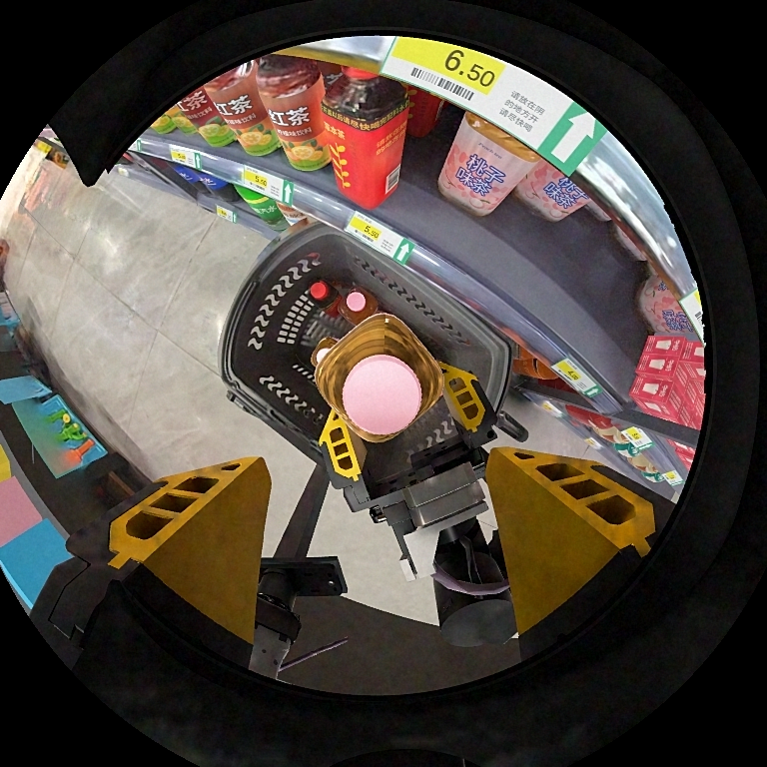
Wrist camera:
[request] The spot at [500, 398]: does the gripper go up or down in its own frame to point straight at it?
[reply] down
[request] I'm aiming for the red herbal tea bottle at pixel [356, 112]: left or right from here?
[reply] left
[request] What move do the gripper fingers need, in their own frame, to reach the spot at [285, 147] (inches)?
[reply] left: 4.2 in, up: 7.8 in and forward: 11.8 in
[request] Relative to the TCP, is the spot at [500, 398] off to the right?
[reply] yes
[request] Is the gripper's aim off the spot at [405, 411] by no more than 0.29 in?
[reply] no
